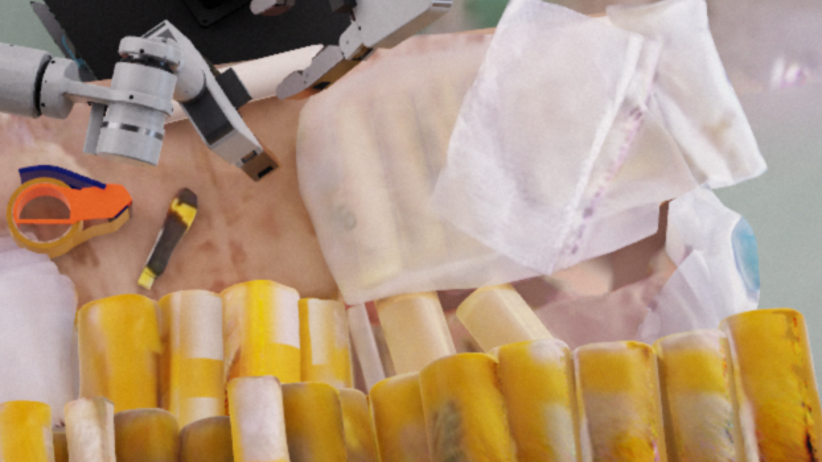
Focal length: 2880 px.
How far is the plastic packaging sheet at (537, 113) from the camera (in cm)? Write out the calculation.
Real span ≈ 33.3 cm
Opposite edges: (483, 243), (579, 13)
Span in pixels = √((579 - 483)² + (243 - 13)²) = 249 px
Distance from the camera = focal length · real span / span in pixels = 2880 · 33.3 / 249 = 385.2 cm
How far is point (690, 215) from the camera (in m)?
3.690
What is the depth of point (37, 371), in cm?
349.3
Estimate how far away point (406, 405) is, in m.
3.249
